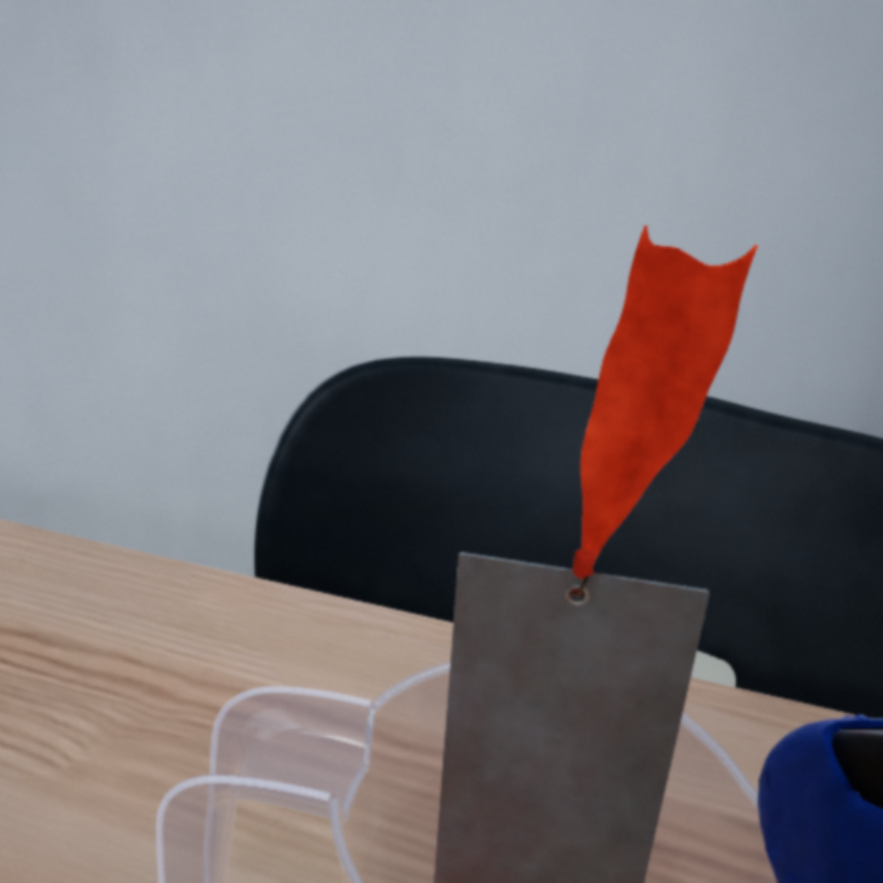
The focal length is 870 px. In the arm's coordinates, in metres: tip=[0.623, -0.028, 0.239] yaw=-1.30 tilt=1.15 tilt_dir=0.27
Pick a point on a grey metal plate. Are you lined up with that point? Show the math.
Grey metal plate: pixel (564, 807)
Where the gripper would land if it went straight down: below the image
Gap right in the image ~ 0.043 m
Gap up in the image ~ 0.059 m
Image right, in the arm's axes = (cos(yaw), sin(yaw)) = (cos(-1.30), sin(-1.30)) = (0.267, -0.964)
Image up, in the arm's axes = (-sin(yaw), cos(yaw)) = (0.964, 0.267)
Move = gap right * image right + gap up * image up = 0.043 * (0.267, -0.964) + 0.059 * (0.964, 0.267) = (0.068, -0.026) m
New position = tip + move = (0.623, -0.028) + (0.068, -0.026) = (0.691, -0.054) m
Distance to move = sqrt(0.068**2 + (-0.026)**2) = 0.073 m
Lined up (within 0.02 m)? 0.073 >= 0.02, so no
